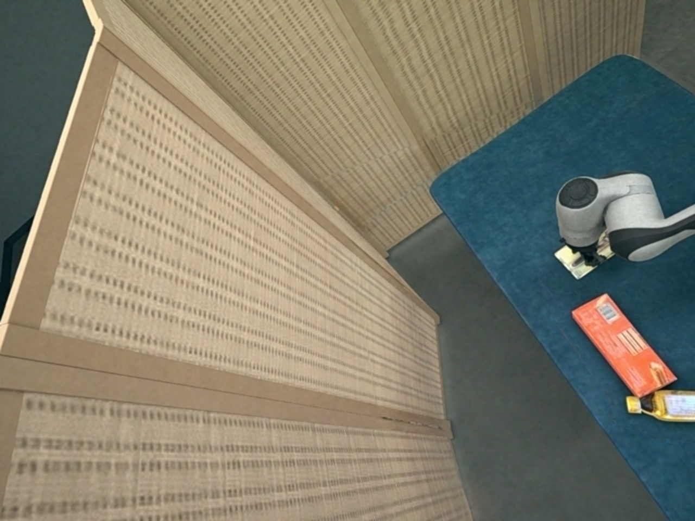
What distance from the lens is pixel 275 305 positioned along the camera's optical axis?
2.962 feet

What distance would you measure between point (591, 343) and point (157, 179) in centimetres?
103.7

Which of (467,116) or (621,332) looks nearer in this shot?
(621,332)

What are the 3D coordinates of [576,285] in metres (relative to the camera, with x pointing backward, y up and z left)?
(-1.137, -0.065, -0.600)

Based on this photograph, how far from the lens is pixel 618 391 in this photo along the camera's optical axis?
1011mm

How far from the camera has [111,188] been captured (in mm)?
611

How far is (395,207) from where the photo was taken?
2025 mm

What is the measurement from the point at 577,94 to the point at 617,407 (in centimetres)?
91.9

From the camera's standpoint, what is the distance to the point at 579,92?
1336mm

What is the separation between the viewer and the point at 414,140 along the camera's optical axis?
1738mm

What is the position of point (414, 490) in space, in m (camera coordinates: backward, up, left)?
(-1.270, -0.674, -0.196)

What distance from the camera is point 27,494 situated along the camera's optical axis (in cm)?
42.7

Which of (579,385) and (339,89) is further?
(339,89)

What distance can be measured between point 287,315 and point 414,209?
1297 mm

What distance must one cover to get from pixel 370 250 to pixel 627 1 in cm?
139.7

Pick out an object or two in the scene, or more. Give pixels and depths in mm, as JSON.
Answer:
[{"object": "yellow bottle", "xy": [683, 408], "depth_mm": 898}, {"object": "orange red box", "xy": [614, 346], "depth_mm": 1004}]

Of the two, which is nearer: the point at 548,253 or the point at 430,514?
the point at 548,253

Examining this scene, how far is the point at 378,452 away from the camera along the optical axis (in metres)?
1.155
